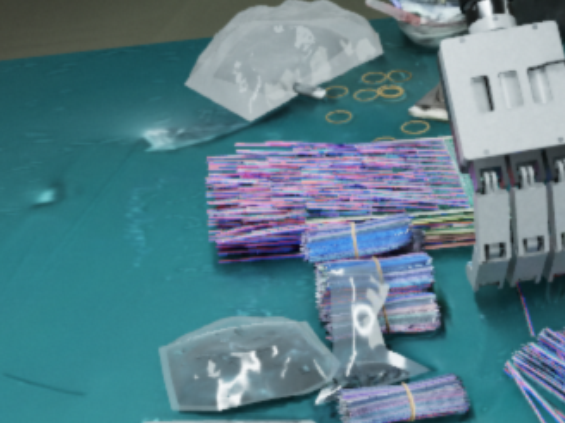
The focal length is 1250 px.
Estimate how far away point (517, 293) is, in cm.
118.5
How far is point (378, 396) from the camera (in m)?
1.04
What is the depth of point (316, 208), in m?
1.27
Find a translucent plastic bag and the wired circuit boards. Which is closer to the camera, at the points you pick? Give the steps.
Translucent plastic bag: at (276, 54), depth ~ 164.0 cm
Wired circuit boards: at (415, 188), depth ~ 127.5 cm
Compare the depths: 127.5 < 164.0
Answer: wired circuit boards
